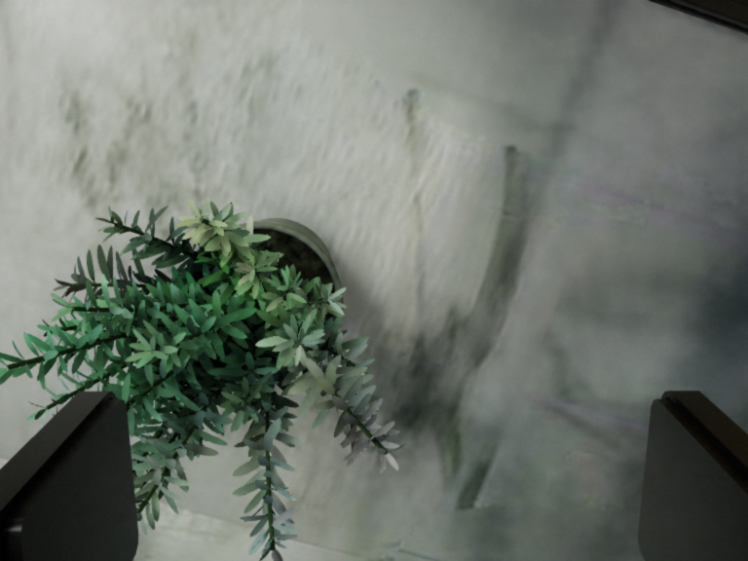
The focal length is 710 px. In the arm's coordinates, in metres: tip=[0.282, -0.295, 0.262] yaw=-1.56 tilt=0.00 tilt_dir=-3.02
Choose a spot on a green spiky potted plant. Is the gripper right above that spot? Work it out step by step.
Green spiky potted plant: pixel (290, 305)
Going straight down, the gripper lands at: (379, 231)
Error right in the image: about -0.030 m
Error up in the image: about -0.005 m
Image right, in the arm's axes = (cos(yaw), sin(yaw)) = (cos(-1.56), sin(-1.56)) = (0.011, -1.000)
Image up, in the arm's axes = (-sin(yaw), cos(yaw)) = (1.000, 0.011)
Move = error right * image right + error up * image up = -0.030 * (0.011, -1.000) + (-0.005) * (1.000, 0.011) = (-0.005, 0.030) m
New position = tip + move = (0.282, -0.295) + (-0.005, 0.030) = (0.277, -0.265) m
Length of the move = sqrt((-0.005)^2 + 0.030^2) = 0.030 m
Lined up (within 0.02 m)? 0.030 >= 0.02, so no
